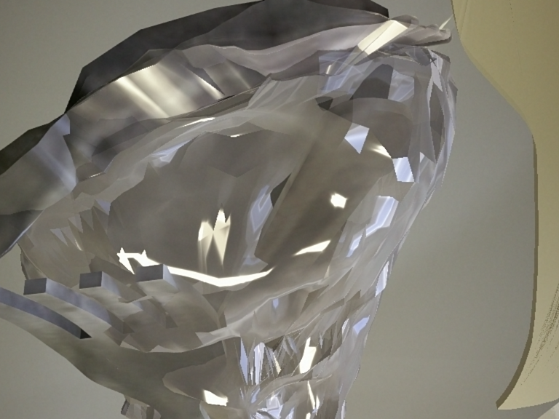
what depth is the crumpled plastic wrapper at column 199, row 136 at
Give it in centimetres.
8.8

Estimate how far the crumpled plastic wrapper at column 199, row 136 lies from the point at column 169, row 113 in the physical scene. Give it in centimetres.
0.6

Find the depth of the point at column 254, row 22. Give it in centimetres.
7.6

